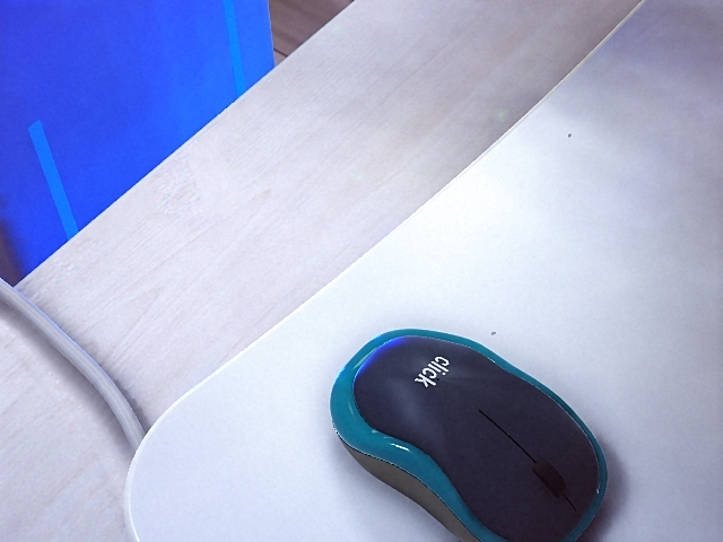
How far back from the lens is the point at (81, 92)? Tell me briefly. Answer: The camera is 97 centimetres from the point at (81, 92).
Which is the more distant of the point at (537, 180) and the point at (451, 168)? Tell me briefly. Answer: the point at (451, 168)
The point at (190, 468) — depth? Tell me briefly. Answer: Estimated at 40 centimetres.
